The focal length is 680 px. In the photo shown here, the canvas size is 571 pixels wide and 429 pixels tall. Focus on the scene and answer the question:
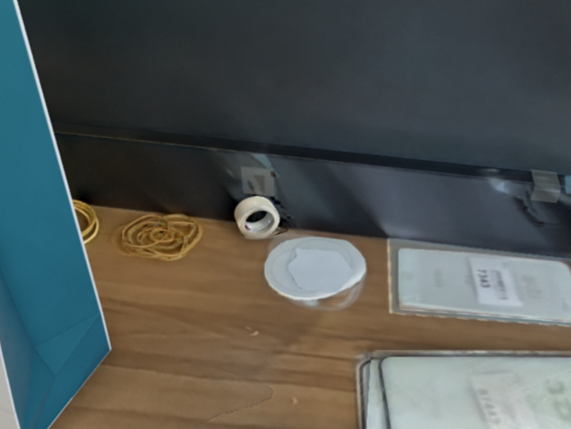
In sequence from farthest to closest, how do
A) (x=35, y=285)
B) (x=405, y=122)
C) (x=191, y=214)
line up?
(x=191, y=214) → (x=405, y=122) → (x=35, y=285)

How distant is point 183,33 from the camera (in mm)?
477

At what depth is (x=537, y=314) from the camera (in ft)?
1.530

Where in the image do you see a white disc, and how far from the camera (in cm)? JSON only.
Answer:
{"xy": [319, 263], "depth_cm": 49.6}

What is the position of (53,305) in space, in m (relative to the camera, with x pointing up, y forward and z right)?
(-0.050, 0.380, -0.129)

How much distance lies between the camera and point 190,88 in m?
0.504

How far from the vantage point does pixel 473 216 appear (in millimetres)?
503

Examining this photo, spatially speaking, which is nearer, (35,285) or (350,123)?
(35,285)

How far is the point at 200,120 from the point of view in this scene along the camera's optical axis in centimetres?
52.1

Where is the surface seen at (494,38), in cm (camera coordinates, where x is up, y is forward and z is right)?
(11.8, 44.6, 14.0)

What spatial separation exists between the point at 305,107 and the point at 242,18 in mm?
81

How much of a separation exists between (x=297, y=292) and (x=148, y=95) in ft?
0.614

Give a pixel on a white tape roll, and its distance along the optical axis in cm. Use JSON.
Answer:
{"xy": [272, 217], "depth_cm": 51.7}

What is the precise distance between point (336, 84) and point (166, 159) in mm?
138

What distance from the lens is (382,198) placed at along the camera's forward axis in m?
0.504

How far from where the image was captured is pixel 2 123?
0.304m

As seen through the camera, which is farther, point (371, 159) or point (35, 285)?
point (371, 159)

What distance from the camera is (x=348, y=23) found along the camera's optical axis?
17.91 inches

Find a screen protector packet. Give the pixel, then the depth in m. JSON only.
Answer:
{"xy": [521, 398], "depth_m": 0.409}

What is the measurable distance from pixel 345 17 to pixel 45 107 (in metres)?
0.226
